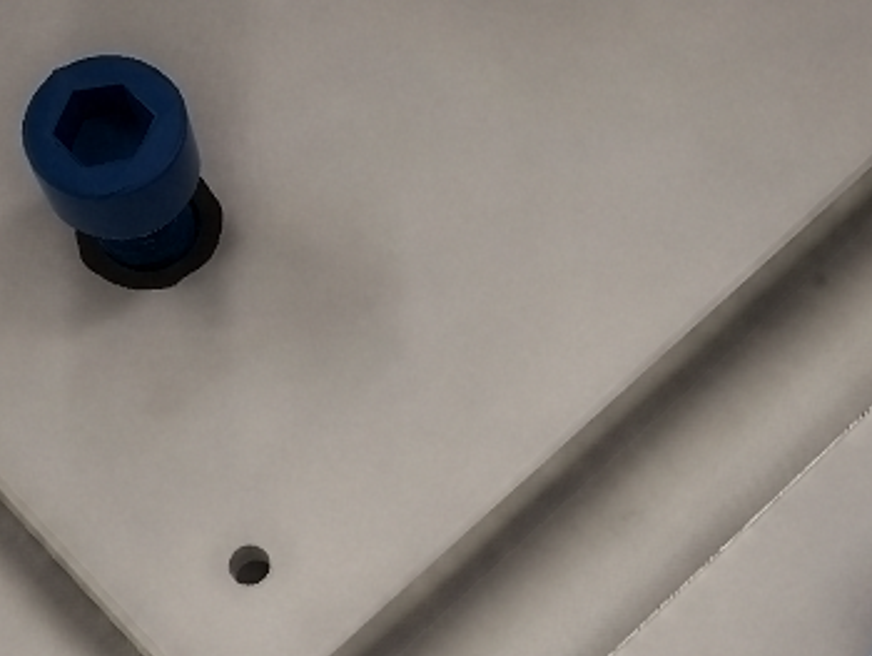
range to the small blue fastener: 18 centimeters
